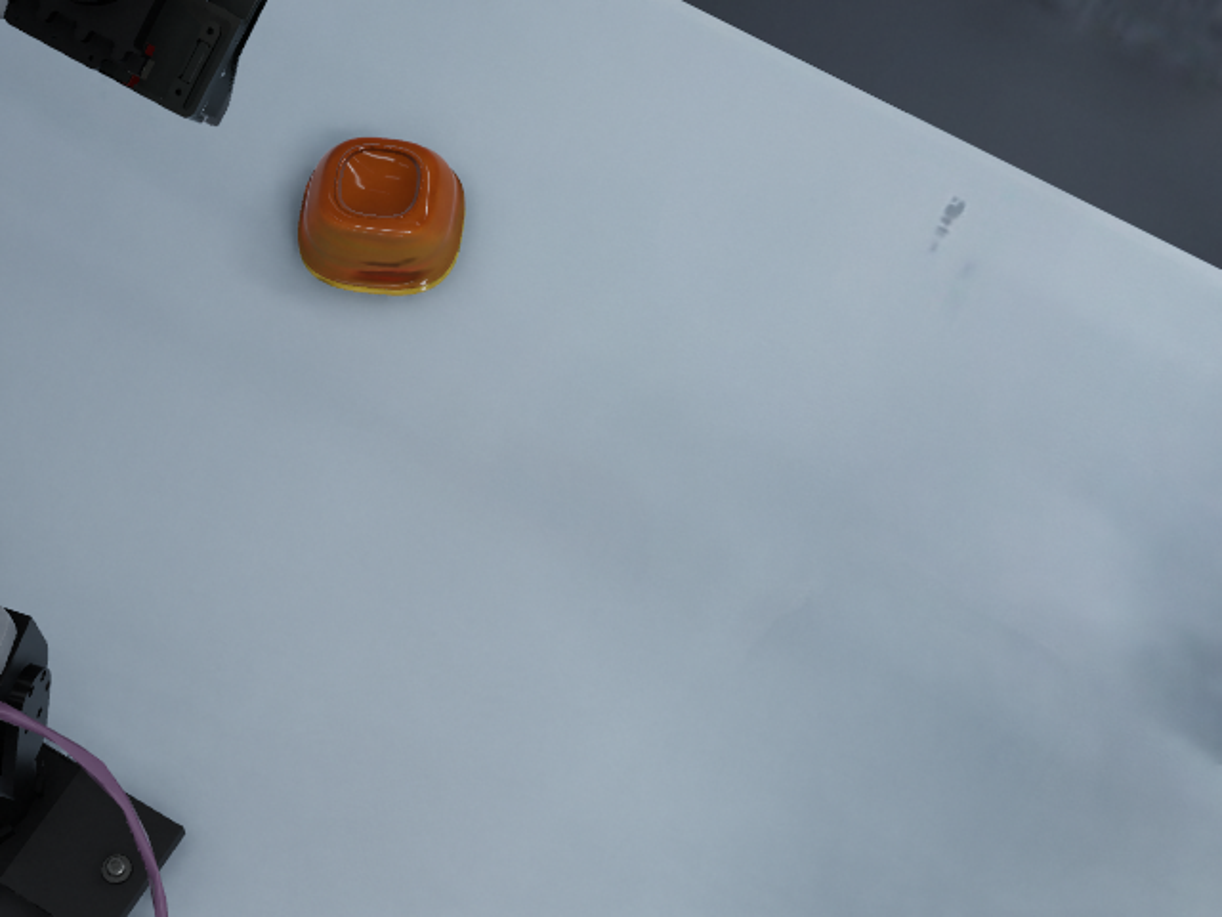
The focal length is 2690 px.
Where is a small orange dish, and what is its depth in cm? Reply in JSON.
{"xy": [365, 213], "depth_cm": 154.6}
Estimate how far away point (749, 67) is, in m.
1.658
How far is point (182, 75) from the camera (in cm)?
117.6
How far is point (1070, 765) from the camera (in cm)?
145.8
